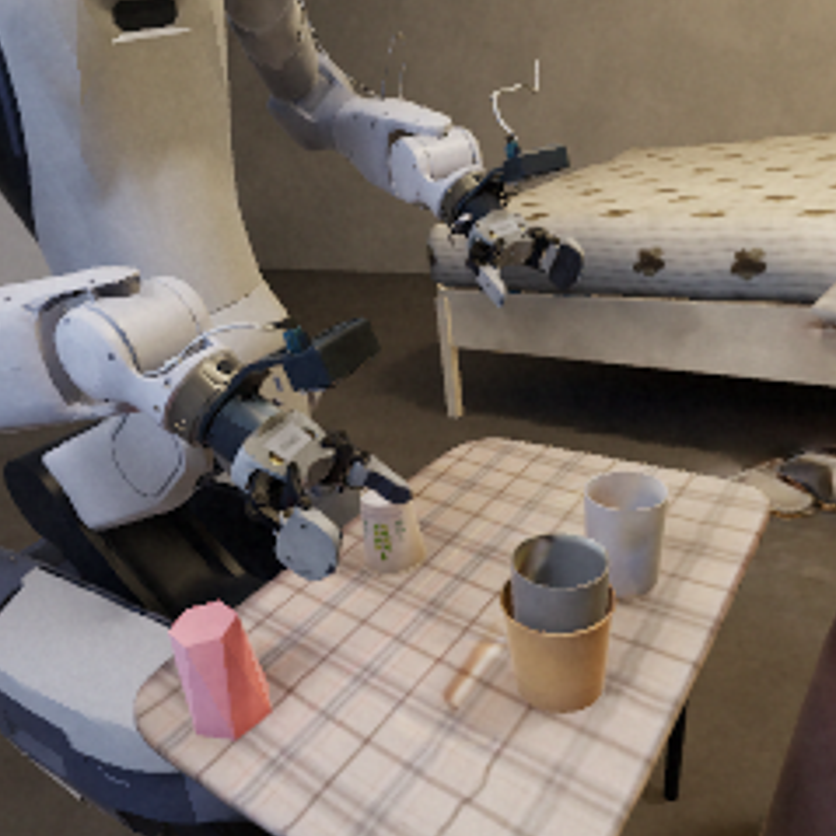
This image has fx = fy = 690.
Width of the cup at 543,578 please. [cm]
=> 6.9
Compute the real length of the pink faceted cup at 222,662. [cm]
=> 11.3
Which of these is closer to the viewer: the cup at 543,578 or the paper cup at 404,554?
=> cup
Find the distance between the pink faceted cup at 222,662 and the camera. [cm]
=> 54.3
What distance separates the tan cup at 568,676 from the cup at 543,578? [cm]
=> 8.2
Do you know how wide the pink faceted cup at 222,662 is? [cm]
=> 6.1
